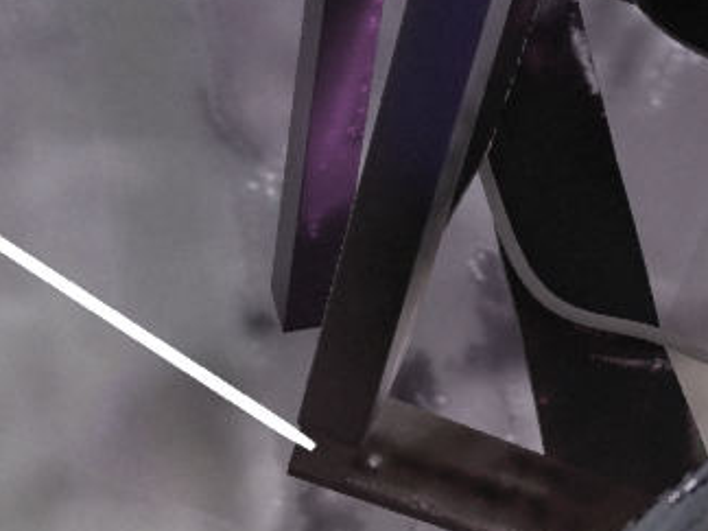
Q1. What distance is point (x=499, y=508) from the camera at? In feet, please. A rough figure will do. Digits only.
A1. 5

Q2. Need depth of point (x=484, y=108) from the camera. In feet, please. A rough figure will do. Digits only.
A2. 5

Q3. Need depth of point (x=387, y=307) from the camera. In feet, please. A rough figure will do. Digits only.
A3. 4

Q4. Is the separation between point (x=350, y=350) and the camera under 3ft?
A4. No

